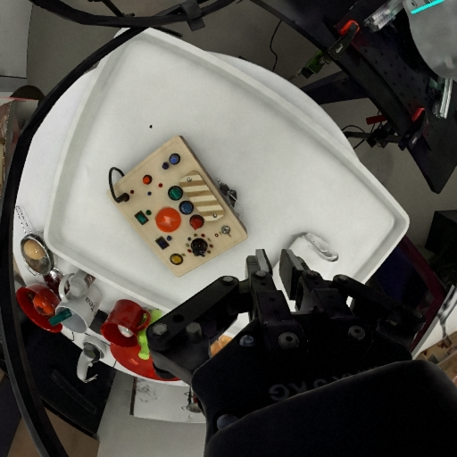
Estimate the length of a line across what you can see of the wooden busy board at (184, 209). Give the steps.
Real size ≈ 19.4 cm
Edge pixels: (143, 159), (221, 253)
Size in the image = √((221 - 143)² + (253 - 159)²) = 122 px
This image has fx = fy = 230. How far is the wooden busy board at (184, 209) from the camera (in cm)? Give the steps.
Depth = focal length · real size / size in the image = 230 · 19.4 / 122 = 36.6 cm
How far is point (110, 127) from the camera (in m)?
0.309
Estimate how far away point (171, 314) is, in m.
0.086
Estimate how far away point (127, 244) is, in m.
0.399
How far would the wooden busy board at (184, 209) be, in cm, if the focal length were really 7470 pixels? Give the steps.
Depth = focal length · real size / size in the image = 7470 · 19.4 / 122 = 1187.9 cm
